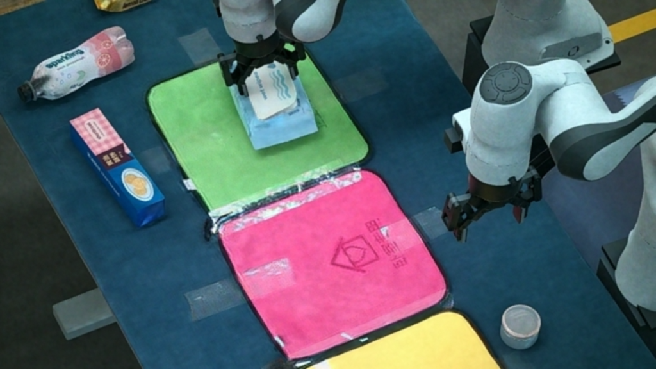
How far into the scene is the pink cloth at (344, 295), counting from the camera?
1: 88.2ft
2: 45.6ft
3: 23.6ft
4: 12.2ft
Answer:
4
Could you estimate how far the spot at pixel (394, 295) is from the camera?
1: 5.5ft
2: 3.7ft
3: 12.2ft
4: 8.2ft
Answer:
3
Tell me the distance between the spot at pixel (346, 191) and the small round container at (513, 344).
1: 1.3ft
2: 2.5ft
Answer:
1
